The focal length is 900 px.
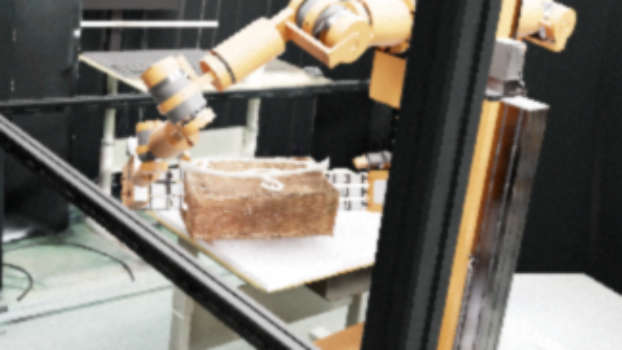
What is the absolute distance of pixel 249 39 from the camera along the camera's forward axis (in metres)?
1.759

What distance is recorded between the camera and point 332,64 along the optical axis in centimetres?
175.0

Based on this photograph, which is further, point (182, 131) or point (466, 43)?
point (182, 131)

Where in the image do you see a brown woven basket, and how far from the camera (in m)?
[209,194], 2.251 m

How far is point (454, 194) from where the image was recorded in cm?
100.2

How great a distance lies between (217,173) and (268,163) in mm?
211

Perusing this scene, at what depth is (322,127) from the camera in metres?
4.043

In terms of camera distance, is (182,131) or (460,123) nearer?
(460,123)

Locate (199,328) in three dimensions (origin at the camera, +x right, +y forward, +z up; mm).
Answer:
(-313, 2644, -437)

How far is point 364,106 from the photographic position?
401.0 cm

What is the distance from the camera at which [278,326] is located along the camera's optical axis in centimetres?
128.2

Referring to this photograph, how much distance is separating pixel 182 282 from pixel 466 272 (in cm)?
88.3

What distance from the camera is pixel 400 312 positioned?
1.029m

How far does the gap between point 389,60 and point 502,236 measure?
0.472 m

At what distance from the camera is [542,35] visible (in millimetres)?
2320

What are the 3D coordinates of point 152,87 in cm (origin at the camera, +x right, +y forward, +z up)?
(-29.4, 170.8, 16.6)

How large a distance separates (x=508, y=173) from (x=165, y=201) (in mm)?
883
